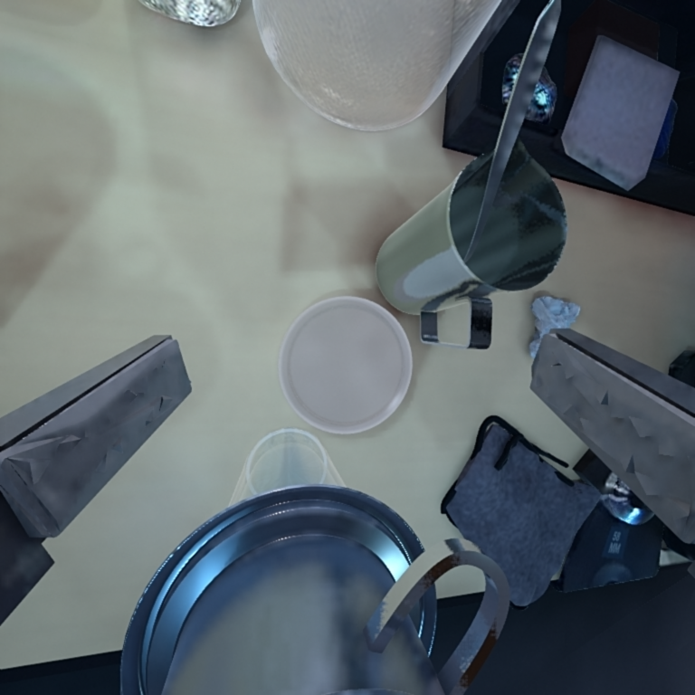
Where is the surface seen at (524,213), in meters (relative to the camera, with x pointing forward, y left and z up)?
(0.161, -0.098, 0.075)

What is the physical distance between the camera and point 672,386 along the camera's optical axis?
4.5 cm

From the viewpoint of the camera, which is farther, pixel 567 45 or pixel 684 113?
pixel 684 113

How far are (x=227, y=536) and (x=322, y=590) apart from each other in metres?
0.032

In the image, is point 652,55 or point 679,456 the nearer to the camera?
point 679,456

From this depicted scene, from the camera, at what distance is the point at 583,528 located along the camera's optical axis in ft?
0.881

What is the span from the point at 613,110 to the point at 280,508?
0.327m

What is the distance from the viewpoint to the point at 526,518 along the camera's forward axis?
0.816 ft

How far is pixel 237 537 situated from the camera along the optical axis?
83mm

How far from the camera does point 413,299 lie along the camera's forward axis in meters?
0.194

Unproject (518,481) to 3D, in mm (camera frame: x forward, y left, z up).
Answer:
(249, -147, -116)

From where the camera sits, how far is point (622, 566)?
0.280 m

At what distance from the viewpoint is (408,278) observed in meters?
0.179

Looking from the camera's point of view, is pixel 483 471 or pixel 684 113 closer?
pixel 483 471

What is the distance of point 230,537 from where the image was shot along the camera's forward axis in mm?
83

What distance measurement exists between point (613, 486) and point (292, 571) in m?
0.336
